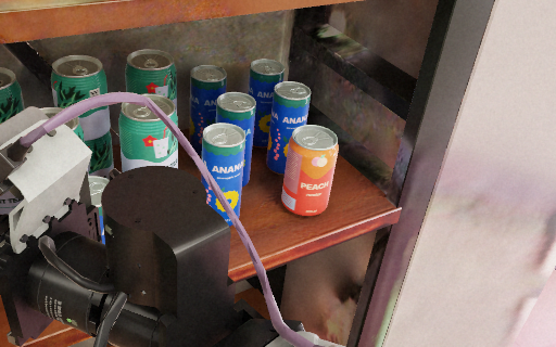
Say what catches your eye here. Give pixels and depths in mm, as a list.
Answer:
- orange red can (307, 181): 741 mm

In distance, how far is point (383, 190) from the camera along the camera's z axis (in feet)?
2.829

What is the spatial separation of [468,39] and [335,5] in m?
0.306

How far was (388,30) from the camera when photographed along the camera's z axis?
2.800 feet

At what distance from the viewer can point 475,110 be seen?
2.593 feet

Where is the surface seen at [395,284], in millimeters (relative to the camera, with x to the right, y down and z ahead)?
(197, 186, 954)

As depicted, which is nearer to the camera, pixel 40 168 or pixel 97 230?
pixel 40 168

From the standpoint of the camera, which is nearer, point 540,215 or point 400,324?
point 400,324

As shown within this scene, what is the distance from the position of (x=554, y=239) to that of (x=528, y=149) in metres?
0.403

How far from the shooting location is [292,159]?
73.7 centimetres

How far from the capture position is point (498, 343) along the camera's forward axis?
1446 mm

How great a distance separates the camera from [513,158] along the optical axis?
93.2 centimetres

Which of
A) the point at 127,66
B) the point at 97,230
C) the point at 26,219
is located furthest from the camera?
the point at 127,66

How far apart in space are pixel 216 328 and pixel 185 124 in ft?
2.178

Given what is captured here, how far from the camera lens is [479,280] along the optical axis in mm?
1143

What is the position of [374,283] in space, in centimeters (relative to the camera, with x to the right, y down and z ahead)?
(15.4, 17.7, 91.5)

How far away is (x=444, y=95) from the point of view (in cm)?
73.4

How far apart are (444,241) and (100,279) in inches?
28.57
